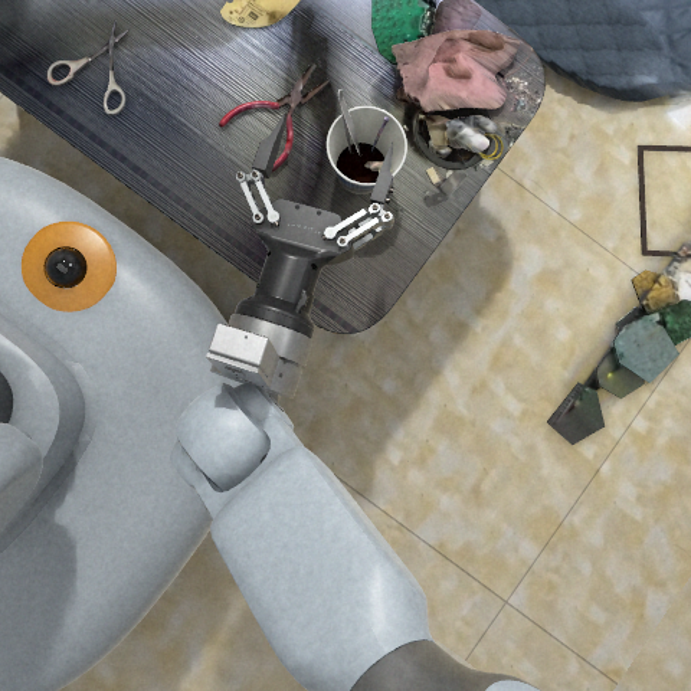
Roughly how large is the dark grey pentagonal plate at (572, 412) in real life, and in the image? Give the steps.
True span ≈ 7.8 cm
Edges: (564, 437), (597, 396)
Span in the image = √((597 − 564)² + (437 − 396)²) = 53 px
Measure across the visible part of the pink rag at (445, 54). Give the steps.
True span ≈ 13.2 cm
Edges: (396, 57), (516, 52)
Span in the image = √((516 − 396)² + (57 − 52)²) = 120 px
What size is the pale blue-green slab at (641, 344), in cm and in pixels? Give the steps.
True span ≈ 8.7 cm
Edges: (630, 322), (657, 375)
Span in the image = √((657 − 630)² + (375 − 322)²) = 59 px
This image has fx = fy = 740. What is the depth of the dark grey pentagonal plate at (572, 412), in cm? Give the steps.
Distance = focal length × true span ÷ span in the image = 740 × 7.8 ÷ 53 = 108.9 cm
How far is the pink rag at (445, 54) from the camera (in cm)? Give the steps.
Distance = focal length × true span ÷ span in the image = 740 × 13.2 ÷ 120 = 81.4 cm
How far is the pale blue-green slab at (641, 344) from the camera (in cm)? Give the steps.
Distance = focal length × true span ÷ span in the image = 740 × 8.7 ÷ 59 = 109.1 cm
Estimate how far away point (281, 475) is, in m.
0.54
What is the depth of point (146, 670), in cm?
101.8
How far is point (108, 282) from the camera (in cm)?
76.9
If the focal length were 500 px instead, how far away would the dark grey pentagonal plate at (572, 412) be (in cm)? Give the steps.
Distance = focal length × true span ÷ span in the image = 500 × 7.8 ÷ 53 = 73.6 cm
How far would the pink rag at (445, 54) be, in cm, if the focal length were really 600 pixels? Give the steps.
Distance = focal length × true span ÷ span in the image = 600 × 13.2 ÷ 120 = 66.0 cm
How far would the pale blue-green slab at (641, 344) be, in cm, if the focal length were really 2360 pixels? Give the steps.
Distance = focal length × true span ÷ span in the image = 2360 × 8.7 ÷ 59 = 348.0 cm
